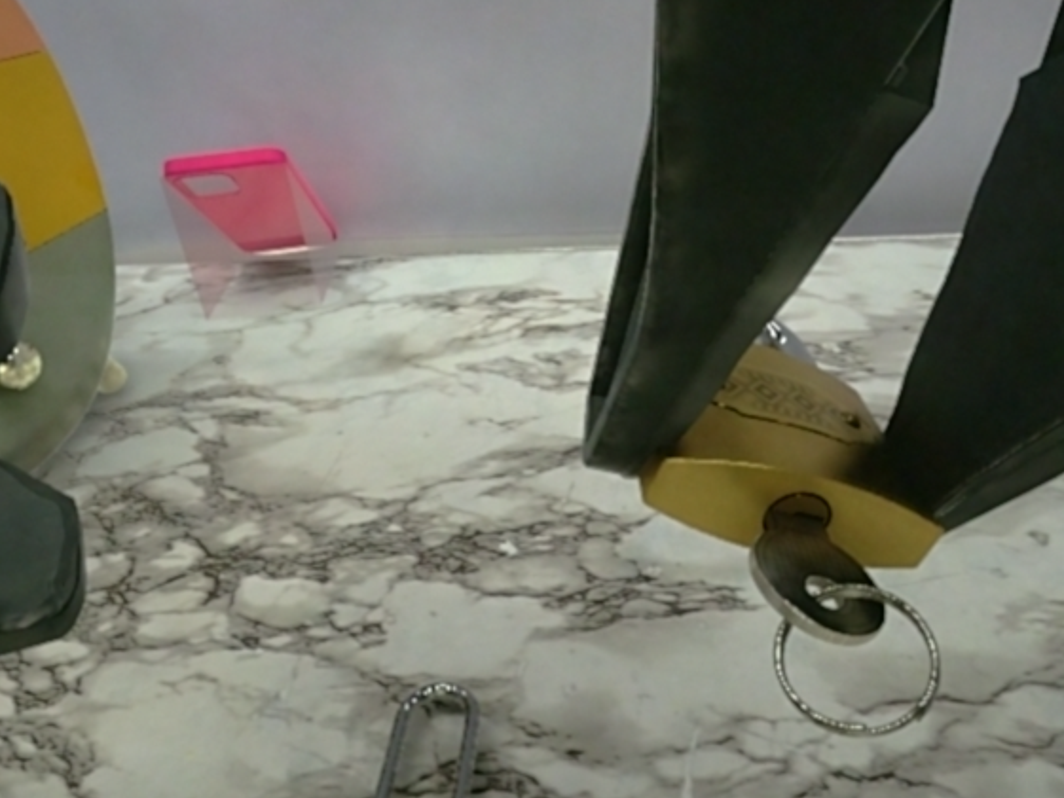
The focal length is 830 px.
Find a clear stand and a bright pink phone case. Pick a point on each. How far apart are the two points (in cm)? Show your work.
Clear stand: pixel (262, 228), depth ≈ 50.9 cm
Bright pink phone case: pixel (188, 162), depth ≈ 48.9 cm
Difference across the image ≈ 5.1 cm
Depth difference = 50.9 - 48.9 = 2.0 cm
Distance = √(difference across the image² + depth difference²) = √(5.1² + 2.0²) = 5.5 cm
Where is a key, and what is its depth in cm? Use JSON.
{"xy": [812, 552], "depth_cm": 9.3}
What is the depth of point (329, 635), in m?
0.28
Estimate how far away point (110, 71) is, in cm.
62.4
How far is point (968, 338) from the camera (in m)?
0.11
